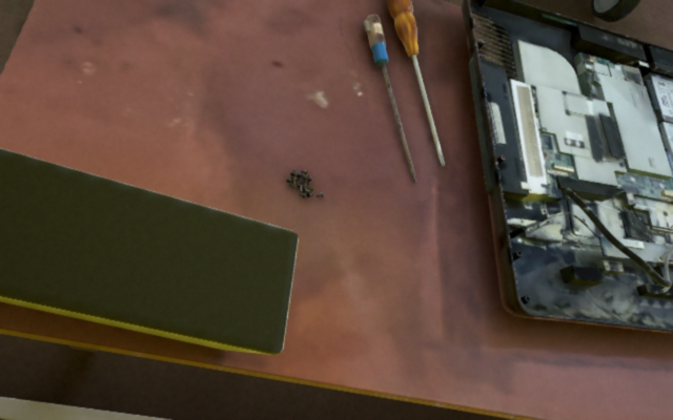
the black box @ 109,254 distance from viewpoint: 25 centimeters
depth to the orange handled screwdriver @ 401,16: 59 centimeters
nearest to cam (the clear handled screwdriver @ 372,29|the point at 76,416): The clear handled screwdriver @ 372,29
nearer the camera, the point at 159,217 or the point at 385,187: The point at 159,217
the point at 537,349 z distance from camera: 51 centimeters
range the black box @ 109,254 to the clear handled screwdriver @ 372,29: 40 centimeters
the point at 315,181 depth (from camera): 50 centimeters
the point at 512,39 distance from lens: 65 centimeters
